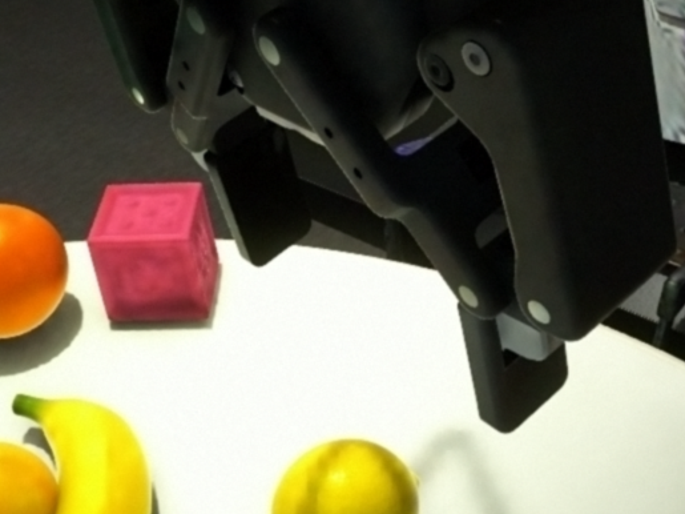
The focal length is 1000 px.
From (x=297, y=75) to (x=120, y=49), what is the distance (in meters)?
0.089

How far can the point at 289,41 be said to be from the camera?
0.573 ft

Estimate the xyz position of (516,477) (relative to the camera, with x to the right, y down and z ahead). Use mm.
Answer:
(78, 99, 453)

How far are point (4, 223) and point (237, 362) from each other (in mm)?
140

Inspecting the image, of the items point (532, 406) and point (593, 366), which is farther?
point (593, 366)

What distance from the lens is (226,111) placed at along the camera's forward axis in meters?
0.237

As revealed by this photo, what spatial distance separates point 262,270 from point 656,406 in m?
0.230

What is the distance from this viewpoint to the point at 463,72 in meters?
0.145

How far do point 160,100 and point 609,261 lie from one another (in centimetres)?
13.7

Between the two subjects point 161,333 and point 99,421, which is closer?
point 99,421

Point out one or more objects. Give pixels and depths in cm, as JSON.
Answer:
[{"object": "yellow lemon", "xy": [322, 500], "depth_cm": 38.6}, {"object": "pink block", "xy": [168, 236], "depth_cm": 52.0}, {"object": "yellow banana", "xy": [100, 444], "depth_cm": 43.3}]

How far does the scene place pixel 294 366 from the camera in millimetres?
517

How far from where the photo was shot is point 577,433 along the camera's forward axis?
1.547 feet

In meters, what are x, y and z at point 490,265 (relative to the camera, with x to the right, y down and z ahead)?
(0.026, 0.002, 0.180)

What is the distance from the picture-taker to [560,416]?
481 millimetres

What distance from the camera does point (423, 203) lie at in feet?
0.583

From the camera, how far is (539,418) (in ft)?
1.575

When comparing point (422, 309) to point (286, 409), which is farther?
point (422, 309)
